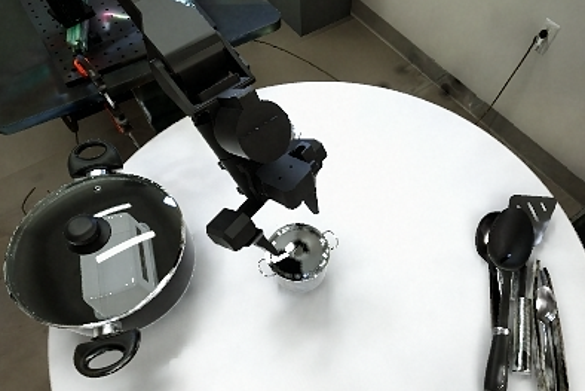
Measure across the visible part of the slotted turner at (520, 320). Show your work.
Physical size ≈ 17.5 cm
Edge pixels: (520, 267), (522, 374)
Size in the image = √((522 − 520)² + (374 − 267)²) = 107 px
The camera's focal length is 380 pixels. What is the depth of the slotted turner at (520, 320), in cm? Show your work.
Distance = focal length × physical size / size in the image = 380 × 17.5 / 107 = 62.1 cm
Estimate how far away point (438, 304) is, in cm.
61.9
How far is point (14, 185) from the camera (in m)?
1.574
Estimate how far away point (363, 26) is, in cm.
206.6
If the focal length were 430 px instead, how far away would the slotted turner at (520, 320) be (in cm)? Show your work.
Distance = focal length × physical size / size in the image = 430 × 17.5 / 107 = 70.3 cm
